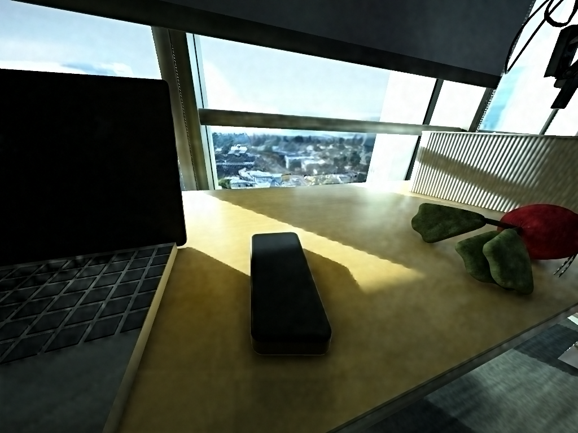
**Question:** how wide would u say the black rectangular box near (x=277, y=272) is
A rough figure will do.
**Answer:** Looks like 6 cm.

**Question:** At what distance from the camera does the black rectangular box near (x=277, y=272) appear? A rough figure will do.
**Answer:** Estimated at 18 cm.

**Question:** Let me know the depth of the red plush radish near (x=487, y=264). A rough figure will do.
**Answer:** Estimated at 20 cm.

